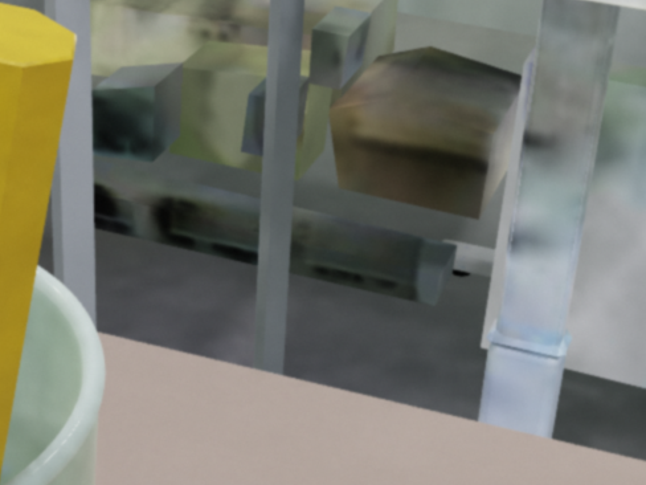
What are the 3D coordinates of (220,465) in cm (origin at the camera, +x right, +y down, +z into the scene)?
(-3.1, 6.7, 45.2)

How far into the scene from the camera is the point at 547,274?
1380mm

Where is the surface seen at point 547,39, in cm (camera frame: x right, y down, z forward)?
(18.9, -17.0, 128.5)

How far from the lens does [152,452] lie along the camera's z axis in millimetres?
456

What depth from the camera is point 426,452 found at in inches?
18.31

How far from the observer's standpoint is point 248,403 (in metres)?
0.48

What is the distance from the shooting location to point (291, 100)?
172.1 cm

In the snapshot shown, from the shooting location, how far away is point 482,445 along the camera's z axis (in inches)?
18.50

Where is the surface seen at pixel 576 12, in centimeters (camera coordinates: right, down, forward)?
(21.0, -19.0, 126.7)

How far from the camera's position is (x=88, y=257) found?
1.31 meters

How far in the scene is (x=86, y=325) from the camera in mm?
213

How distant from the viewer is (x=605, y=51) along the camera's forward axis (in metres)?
1.28
